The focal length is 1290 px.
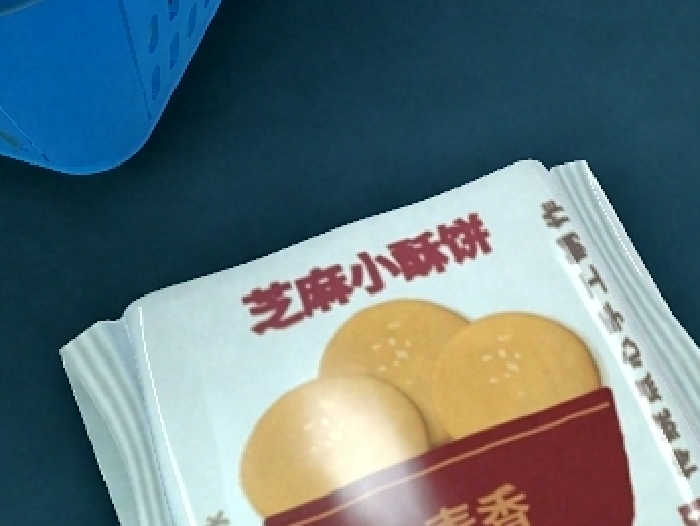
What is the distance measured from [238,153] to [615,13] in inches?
3.25

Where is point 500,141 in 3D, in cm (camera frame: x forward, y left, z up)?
(25.2, -2.9, 2.4)

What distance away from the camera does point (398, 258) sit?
8.27 inches

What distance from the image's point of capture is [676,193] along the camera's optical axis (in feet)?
0.796

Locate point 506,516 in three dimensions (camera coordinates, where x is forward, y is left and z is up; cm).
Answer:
(18.7, -2.3, -3.7)

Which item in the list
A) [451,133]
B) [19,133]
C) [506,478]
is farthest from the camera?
[451,133]

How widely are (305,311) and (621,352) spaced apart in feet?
0.165

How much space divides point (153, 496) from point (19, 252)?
0.063 metres

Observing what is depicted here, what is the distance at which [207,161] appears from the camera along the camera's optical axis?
0.256m

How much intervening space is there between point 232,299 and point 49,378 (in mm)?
48

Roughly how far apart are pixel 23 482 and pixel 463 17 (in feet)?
0.412

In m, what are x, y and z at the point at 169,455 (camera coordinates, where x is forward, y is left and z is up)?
(0.196, 0.027, -0.029)

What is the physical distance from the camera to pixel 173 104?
0.264 meters

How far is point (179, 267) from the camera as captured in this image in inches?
9.67

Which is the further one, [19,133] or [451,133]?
[451,133]

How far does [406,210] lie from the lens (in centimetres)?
21.4

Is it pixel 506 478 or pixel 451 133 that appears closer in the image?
pixel 506 478

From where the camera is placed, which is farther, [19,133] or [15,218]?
[15,218]

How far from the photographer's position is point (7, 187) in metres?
0.258

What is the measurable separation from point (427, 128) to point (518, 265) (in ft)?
0.182

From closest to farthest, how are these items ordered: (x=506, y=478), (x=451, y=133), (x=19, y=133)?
(x=506, y=478) → (x=19, y=133) → (x=451, y=133)

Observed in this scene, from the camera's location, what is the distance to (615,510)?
0.610ft

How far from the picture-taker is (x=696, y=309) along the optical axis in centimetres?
23.1
